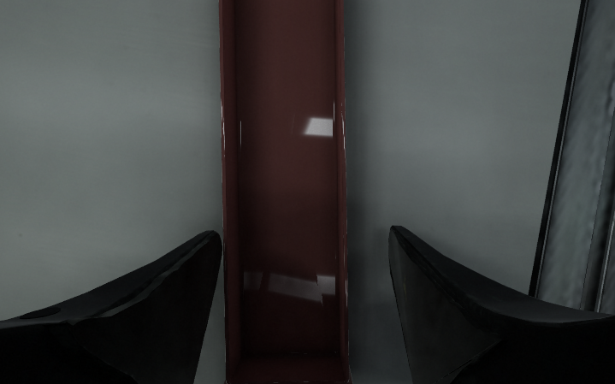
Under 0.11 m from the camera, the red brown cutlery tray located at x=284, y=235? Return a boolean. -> false
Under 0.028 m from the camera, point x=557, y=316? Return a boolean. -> false
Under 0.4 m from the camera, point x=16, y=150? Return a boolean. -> true
